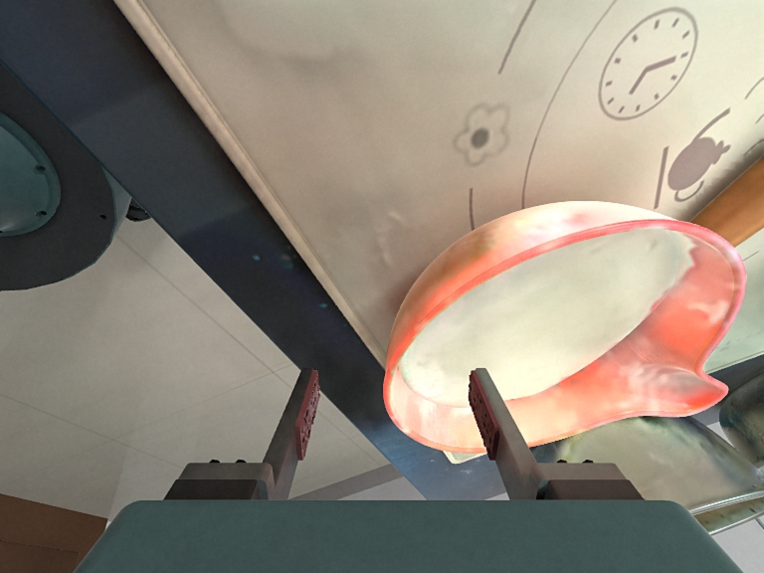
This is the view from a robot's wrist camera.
Input: Distance from the jaw tips to the pink flour bowl @ (588, 282) along the approach axis?
Output: Around 0.012 meters to go.
Input: gripper to the pink flour bowl @ (588, 282): go left or go right?
Output: It's right for the pink flour bowl @ (588, 282).
Input: hmm, the surface at (433, 406)... left of my hand or right?
Output: My answer: right.
